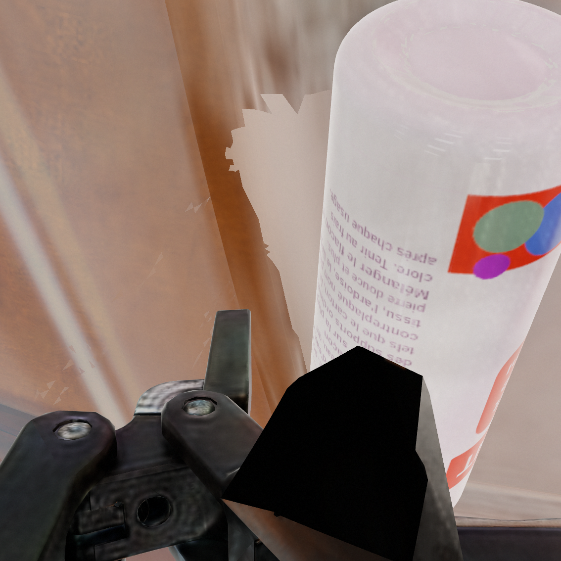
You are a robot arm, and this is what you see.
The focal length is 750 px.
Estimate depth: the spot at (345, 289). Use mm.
I'd estimate 154 mm.
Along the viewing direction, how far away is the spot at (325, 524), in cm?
Estimated at 2.3 cm.
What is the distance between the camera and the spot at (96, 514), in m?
0.111 m or so.
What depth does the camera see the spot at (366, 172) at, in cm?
Roughly 13.0 cm.
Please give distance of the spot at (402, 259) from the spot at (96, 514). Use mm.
Straight line: 68 mm.
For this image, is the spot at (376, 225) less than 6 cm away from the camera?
No
